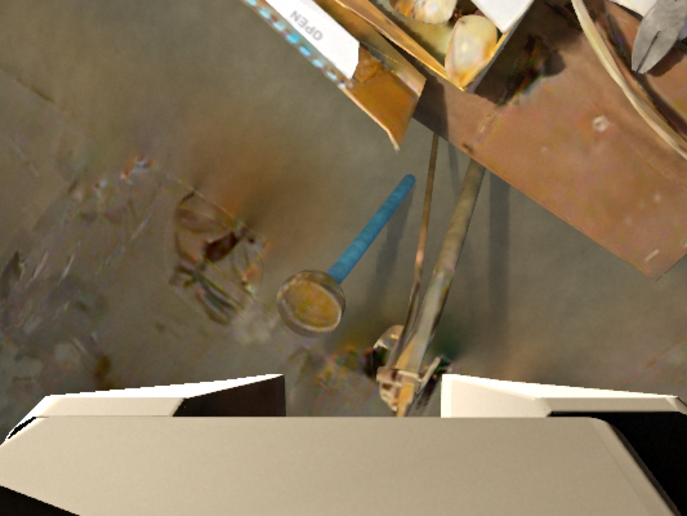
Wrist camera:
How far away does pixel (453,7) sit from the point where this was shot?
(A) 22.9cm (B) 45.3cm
B
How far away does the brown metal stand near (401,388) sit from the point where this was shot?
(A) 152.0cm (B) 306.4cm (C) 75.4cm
C
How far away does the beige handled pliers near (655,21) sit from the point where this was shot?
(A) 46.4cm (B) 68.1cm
A
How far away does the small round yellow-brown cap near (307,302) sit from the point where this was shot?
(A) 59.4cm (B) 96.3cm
B
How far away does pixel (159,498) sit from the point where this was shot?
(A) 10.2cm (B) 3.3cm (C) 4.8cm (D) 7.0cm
D
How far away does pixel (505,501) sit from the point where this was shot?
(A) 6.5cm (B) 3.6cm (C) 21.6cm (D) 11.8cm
A
